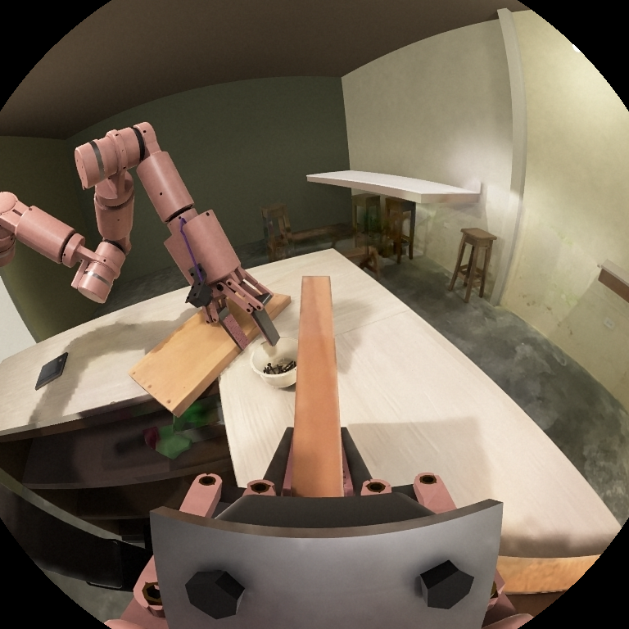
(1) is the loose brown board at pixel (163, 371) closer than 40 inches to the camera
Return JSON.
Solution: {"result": true}
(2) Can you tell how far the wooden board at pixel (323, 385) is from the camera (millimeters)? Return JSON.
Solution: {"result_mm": 112}
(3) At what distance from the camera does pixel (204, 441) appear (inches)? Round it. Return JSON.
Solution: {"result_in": 26}
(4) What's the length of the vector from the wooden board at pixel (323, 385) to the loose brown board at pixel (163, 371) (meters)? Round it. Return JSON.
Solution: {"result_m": 0.43}
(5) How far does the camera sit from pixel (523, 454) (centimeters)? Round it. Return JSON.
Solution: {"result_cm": 24}
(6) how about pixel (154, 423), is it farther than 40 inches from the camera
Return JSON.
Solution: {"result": false}
